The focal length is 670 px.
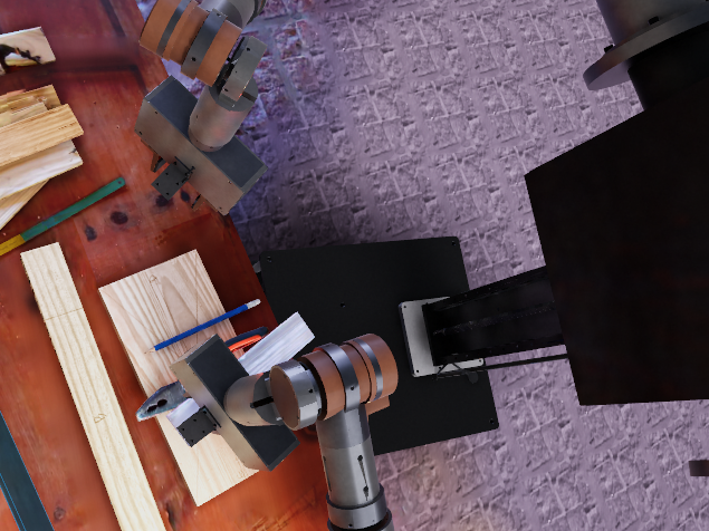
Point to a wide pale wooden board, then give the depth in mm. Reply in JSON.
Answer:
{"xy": [189, 299], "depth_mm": 898}

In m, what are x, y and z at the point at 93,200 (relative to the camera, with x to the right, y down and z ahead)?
(-0.355, -0.088, 0.888)

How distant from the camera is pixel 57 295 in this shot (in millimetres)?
823

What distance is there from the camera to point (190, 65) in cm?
55.5

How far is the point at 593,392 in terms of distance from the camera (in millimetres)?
788

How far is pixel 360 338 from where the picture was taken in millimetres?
592

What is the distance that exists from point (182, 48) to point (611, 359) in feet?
1.804

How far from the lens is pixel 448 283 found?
5.406 feet

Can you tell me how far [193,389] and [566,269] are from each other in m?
0.446

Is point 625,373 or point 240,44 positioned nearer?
point 240,44

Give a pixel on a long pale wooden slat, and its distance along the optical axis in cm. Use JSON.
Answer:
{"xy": [109, 440], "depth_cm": 81.3}

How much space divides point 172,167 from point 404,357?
0.915m

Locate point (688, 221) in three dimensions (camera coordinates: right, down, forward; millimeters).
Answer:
(313, -42, 666)

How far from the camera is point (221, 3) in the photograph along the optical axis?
23.26 inches

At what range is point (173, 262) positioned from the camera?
2.953ft

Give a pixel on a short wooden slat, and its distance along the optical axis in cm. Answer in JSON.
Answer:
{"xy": [55, 124], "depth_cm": 86.2}

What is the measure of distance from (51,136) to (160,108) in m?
0.257

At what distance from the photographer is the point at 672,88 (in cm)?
71.2

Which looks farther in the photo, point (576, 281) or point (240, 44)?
point (576, 281)

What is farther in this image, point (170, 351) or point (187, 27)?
point (170, 351)
